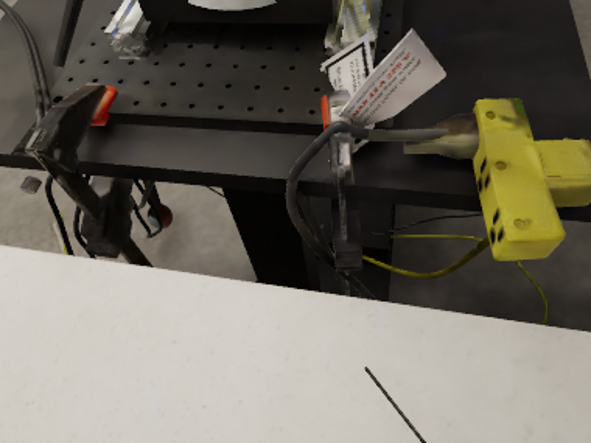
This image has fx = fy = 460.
Input: Which is closer: the power splitter near (529, 219), pixel (484, 252)?
Output: The power splitter near (529, 219)
Input: Pixel (212, 179): less than 20 cm from camera?
Output: No
Input: What's farther from the viewpoint: pixel (422, 2) or pixel (137, 283)?
Output: Pixel (422, 2)
Input: How far away from the viewer does pixel (100, 235) sit? Roughly is fine.
Output: ~39 cm
Input: The power splitter near (529, 219) to pixel (25, 272), how far? Roughly is fine.
Output: ~34 cm
